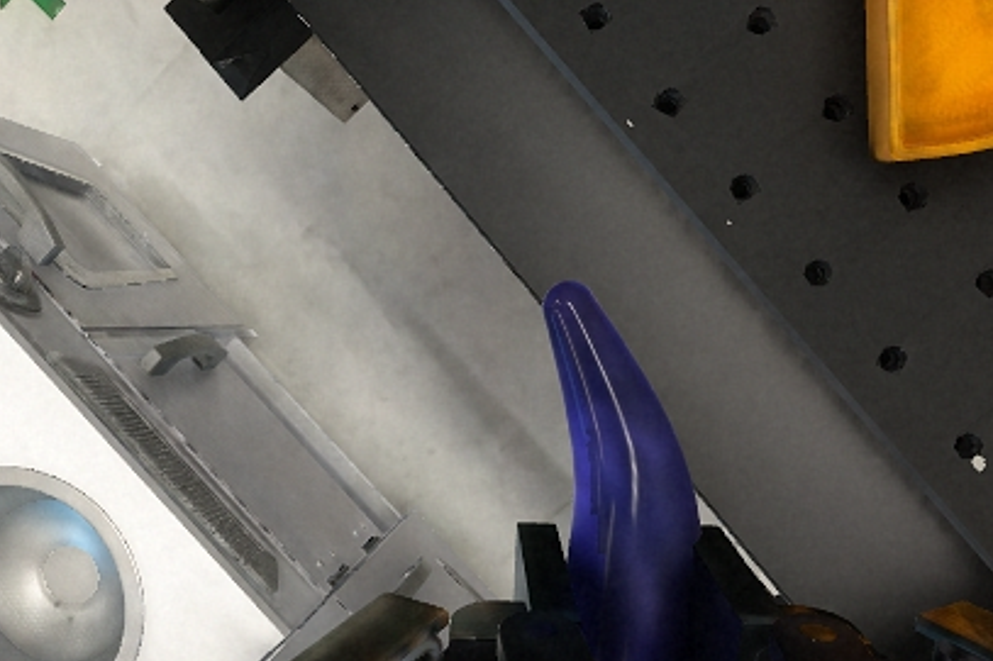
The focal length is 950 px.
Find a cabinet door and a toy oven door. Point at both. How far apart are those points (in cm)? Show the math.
Cabinet door: pixel (289, 481), depth: about 73.3 cm
Toy oven door: pixel (81, 250), depth: about 76.7 cm
Difference across the image: about 25.4 cm
Depth difference = 76.7 - 73.3 = 3.4 cm
Distance = sqrt(difference across the image^2 + depth difference^2) = sqrt(25.4^2 + 3.4^2) = 25.6 cm
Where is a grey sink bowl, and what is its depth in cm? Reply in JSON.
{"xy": [23, 547], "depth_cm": 62.1}
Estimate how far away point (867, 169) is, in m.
0.21
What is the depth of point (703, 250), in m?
0.23
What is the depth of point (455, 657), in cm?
12.9
